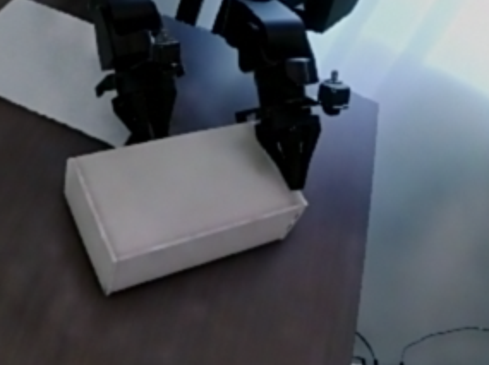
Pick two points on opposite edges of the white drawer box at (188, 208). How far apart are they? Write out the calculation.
True span ≈ 15.4 cm
Edge pixels: (166, 137), (205, 261)
Span in pixels = √((205 − 166)² + (261 − 137)²) = 130 px
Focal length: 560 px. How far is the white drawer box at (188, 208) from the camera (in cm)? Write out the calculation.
Distance = focal length × true span / span in pixels = 560 × 15.4 / 130 = 66.3 cm
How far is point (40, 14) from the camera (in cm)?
80.2
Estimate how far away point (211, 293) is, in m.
0.649
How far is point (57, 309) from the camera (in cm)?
57.6
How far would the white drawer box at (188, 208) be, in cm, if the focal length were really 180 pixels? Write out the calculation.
Distance = focal length × true span / span in pixels = 180 × 15.4 / 130 = 21.3 cm
